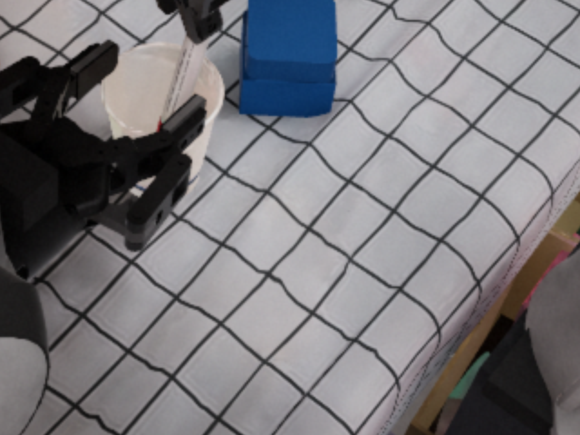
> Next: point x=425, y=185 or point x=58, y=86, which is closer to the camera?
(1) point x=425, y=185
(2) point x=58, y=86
(2) point x=58, y=86
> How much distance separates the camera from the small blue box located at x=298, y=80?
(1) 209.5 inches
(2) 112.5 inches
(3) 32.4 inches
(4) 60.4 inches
(3) 32.4 inches
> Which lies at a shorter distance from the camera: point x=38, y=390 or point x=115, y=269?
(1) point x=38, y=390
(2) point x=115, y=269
(1) point x=38, y=390
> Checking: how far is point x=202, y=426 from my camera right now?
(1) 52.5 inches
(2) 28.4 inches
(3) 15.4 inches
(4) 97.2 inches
(2) 28.4 inches
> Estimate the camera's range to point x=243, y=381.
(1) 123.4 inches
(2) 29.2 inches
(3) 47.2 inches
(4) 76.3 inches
(2) 29.2 inches
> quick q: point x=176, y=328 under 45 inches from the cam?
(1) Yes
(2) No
(1) Yes
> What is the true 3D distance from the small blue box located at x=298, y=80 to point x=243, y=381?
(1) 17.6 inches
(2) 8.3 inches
(2) 8.3 inches
